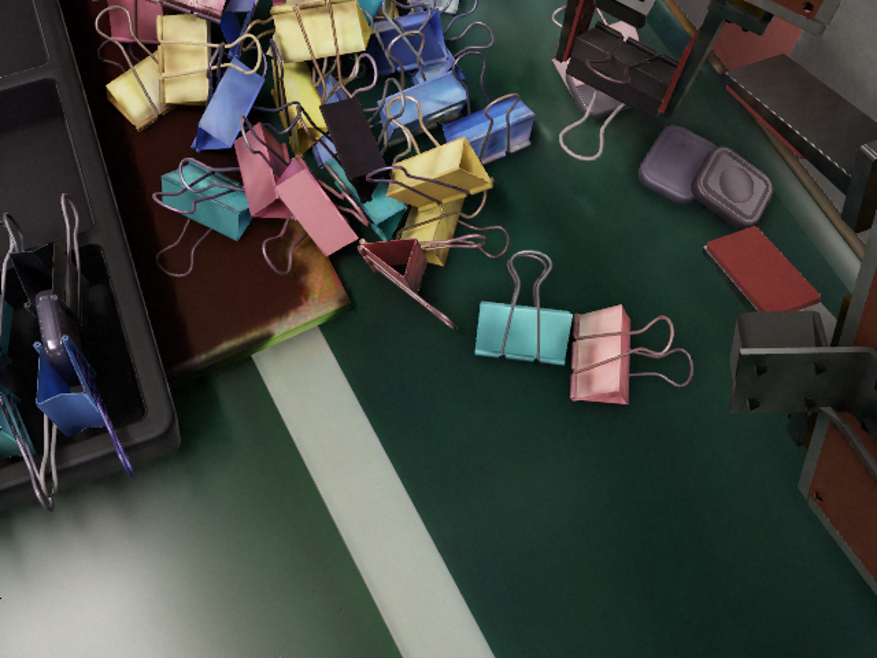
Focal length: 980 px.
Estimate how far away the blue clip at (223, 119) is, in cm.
59.6
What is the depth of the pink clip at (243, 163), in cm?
56.9
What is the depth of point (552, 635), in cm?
51.4
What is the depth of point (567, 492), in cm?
54.3
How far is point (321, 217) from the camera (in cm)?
56.3
